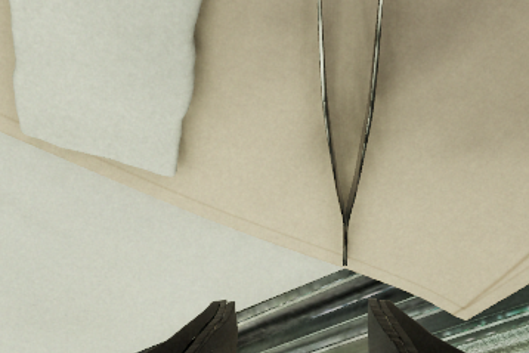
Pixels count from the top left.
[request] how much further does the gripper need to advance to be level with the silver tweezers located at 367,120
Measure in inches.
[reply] around 2.5 in
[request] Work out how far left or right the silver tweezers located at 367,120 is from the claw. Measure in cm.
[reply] right: 2.3 cm
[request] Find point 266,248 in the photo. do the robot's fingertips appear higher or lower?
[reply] lower
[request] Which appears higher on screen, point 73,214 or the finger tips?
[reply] point 73,214
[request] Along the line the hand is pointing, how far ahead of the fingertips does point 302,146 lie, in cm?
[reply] around 7.2 cm
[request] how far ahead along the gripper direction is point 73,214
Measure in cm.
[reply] around 7.8 cm
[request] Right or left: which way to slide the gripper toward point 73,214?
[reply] left
